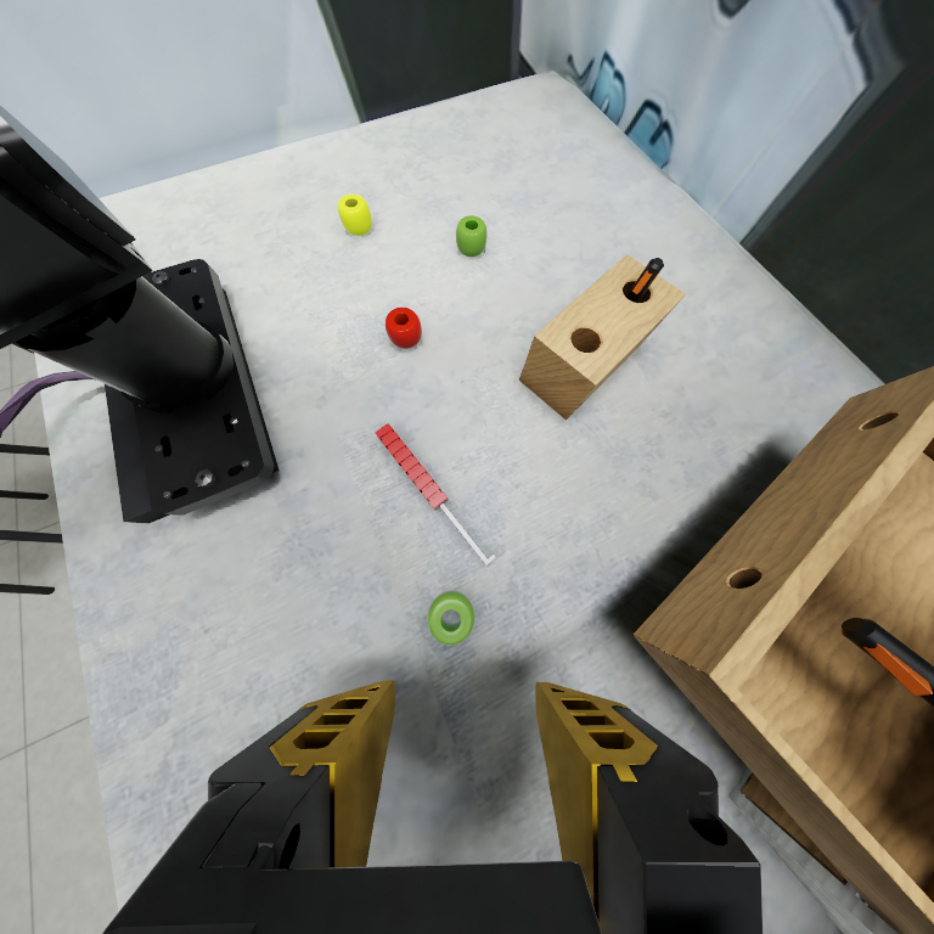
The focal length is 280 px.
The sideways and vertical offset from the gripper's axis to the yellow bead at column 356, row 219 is 99 mm left and 329 mm up.
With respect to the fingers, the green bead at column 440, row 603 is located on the left.
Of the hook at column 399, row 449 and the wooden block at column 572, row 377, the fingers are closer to the hook.
